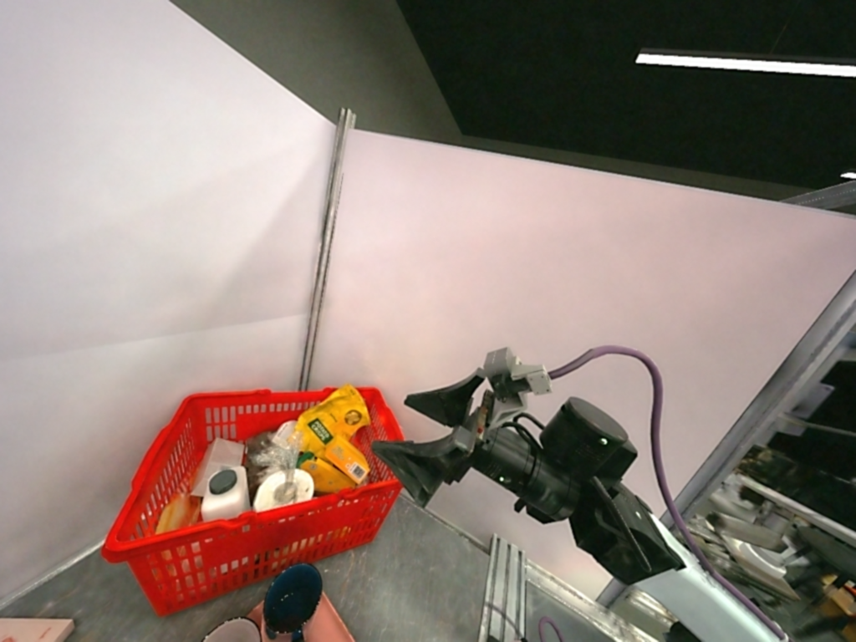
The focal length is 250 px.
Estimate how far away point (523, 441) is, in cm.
27.1
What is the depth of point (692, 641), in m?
0.302
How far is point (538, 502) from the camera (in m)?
0.252
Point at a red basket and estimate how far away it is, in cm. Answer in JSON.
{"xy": [272, 536], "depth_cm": 43.5}
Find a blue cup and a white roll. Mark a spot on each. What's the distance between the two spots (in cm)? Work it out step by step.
Blue cup: at (284, 604), depth: about 46.2 cm
White roll: at (283, 481), depth: about 49.0 cm
Offset across the image: about 21.1 cm
Depth offset = 49.0 - 46.2 = 2.8 cm
Distance = sqrt(offset across the image^2 + depth offset^2) = sqrt(21.1^2 + 2.8^2) = 21.3 cm
